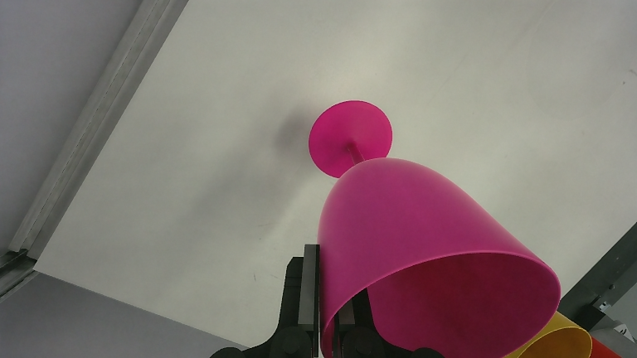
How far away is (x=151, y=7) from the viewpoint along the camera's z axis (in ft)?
0.831

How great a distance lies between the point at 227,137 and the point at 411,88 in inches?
8.45

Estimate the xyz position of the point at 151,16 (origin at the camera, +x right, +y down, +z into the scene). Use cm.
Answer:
(-16.9, -16.4, 26.2)

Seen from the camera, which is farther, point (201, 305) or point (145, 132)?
point (201, 305)

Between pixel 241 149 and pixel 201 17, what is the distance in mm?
128

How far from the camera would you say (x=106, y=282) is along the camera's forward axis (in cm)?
30.0

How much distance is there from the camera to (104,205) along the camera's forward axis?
27.5 centimetres

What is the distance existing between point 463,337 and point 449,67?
0.930 feet

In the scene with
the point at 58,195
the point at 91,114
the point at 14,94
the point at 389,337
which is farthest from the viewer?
the point at 58,195

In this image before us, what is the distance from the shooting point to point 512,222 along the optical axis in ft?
1.268

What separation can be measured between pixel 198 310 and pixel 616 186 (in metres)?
0.644

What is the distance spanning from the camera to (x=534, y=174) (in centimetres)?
36.7

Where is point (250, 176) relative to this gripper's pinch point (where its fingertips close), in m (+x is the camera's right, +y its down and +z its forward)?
(-0.081, -0.043, 0.180)

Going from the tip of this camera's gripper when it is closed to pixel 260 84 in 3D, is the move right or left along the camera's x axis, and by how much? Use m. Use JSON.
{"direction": "left", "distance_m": 0.062}

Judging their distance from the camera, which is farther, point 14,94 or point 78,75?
point 78,75

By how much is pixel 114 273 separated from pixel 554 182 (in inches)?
23.48

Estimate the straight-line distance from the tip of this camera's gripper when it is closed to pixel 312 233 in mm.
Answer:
219

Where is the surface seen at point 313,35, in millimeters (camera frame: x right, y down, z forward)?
(-5, -146, 263)

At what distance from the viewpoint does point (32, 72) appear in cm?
20.0

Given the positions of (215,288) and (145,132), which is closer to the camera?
(145,132)

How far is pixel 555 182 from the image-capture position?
37.9 cm

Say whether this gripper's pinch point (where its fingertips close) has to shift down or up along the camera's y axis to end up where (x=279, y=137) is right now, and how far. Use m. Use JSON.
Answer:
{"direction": "up", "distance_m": 0.087}

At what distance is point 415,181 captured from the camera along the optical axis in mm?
103

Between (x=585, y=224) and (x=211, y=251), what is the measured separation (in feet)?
1.867

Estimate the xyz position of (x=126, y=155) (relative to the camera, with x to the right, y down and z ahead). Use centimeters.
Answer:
(-19.7, -2.4, 26.4)

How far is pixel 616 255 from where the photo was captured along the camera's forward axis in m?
0.459

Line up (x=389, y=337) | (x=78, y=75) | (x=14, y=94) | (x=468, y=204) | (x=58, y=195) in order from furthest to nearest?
(x=58, y=195), (x=78, y=75), (x=14, y=94), (x=389, y=337), (x=468, y=204)
